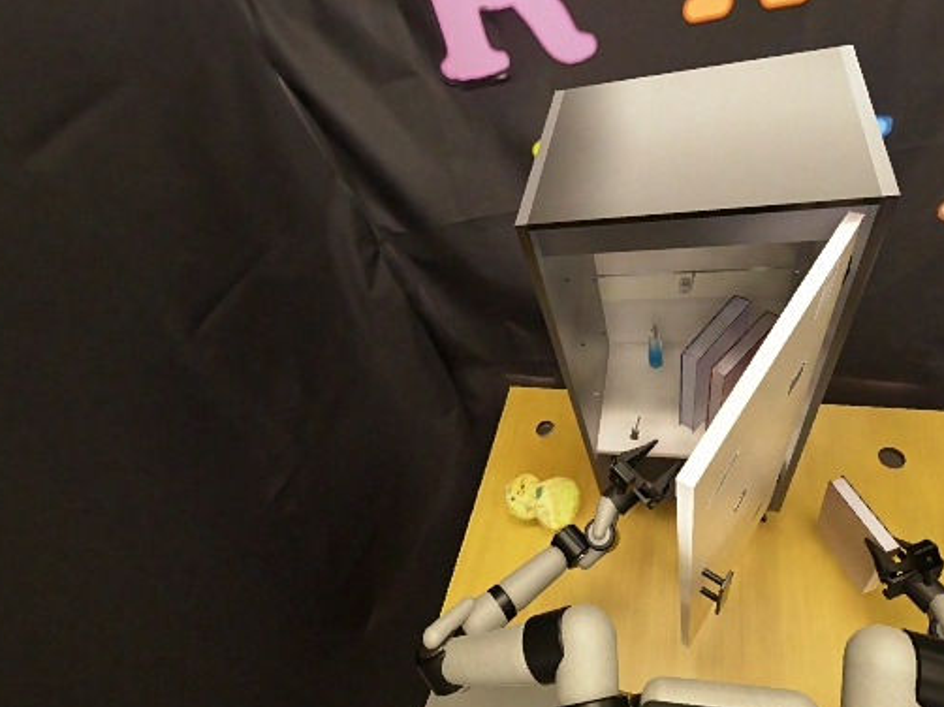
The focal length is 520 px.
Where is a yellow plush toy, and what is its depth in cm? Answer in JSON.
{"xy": [534, 497], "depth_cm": 134.8}
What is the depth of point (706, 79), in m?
0.714
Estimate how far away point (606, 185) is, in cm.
63.1
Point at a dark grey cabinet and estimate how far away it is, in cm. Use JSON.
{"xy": [766, 198], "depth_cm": 55.2}
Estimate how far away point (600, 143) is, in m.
0.685
